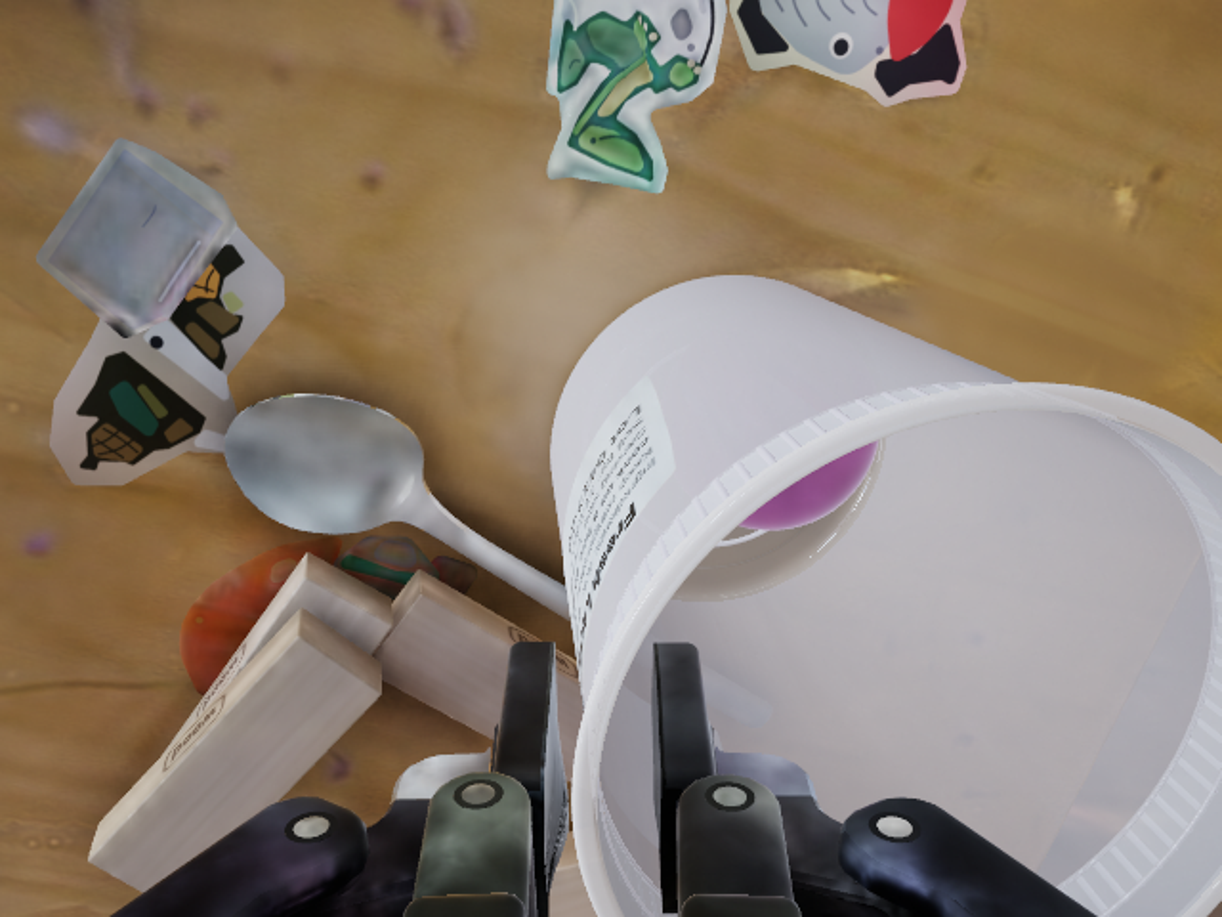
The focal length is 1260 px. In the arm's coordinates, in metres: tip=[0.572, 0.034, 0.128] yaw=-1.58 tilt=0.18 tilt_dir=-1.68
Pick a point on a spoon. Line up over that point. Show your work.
Spoon: at (365, 482)
Spot straight below the gripper: (575, 604)
Offset right in the picture ≈ -0.037 m
Offset up in the picture ≈ -0.008 m (measured in the arm's xy plane; from this camera angle, the point appears above the landing spot)
Picture right, in the arm's axes = (cos(yaw), sin(yaw)) = (cos(-1.58), sin(-1.58)) = (-0.009, -1.000)
Picture up, in the arm's axes = (-sin(yaw), cos(yaw)) = (1.000, -0.009)
Move = offset right × picture right + offset up × picture up = -0.037 × (-0.009, -1.000) + (-0.008) × (1.000, -0.009) = (-0.008, 0.037) m
Target = tip + move = (0.572, 0.034) + (-0.008, 0.037) = (0.564, 0.071) m
Length of the move = √((-0.008)² + 0.037²) = 0.038 m
Lined up to begin with (within 0.02 m)? 0.038 ≥ 0.02, so no
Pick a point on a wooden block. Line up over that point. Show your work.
Wooden block: at (285, 721)
Spot straight below the gripper: (575, 604)
Offset right in the picture ≈ -0.059 m
Offset up in the picture ≈ -0.054 m
Picture right, in the arm's axes = (cos(yaw), sin(yaw)) = (cos(-1.58), sin(-1.58)) = (-0.009, -1.000)
Picture up, in the arm's axes = (-sin(yaw), cos(yaw)) = (1.000, -0.009)
Move = offset right × picture right + offset up × picture up = -0.059 × (-0.009, -1.000) + (-0.054) × (1.000, -0.009) = (-0.053, 0.059) m
Target = tip + move = (0.572, 0.034) + (-0.053, 0.059) = (0.519, 0.093) m
Length of the move = √((-0.053)² + 0.059²) = 0.079 m
Lined up to begin with (within 0.02 m)? 0.079 ≥ 0.02, so no
